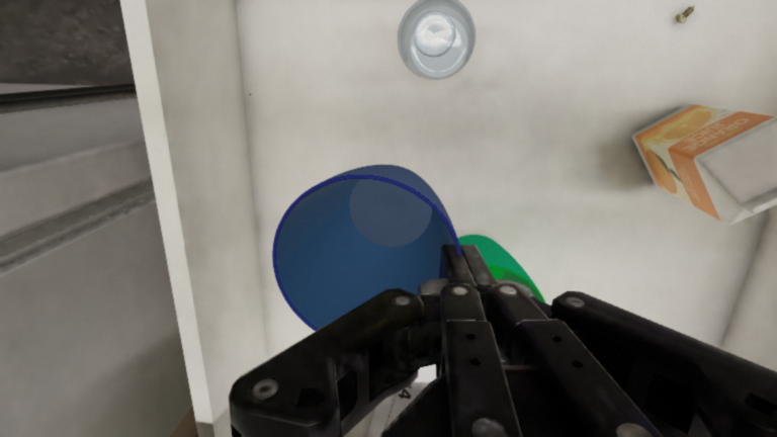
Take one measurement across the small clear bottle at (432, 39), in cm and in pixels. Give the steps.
True size: about 3.5 cm
Edge pixels: (397, 39), (475, 39)
Size in pixels = 475 - 397 = 78 px
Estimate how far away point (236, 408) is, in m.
0.083
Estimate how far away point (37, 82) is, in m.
1.085
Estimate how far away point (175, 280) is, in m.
0.249
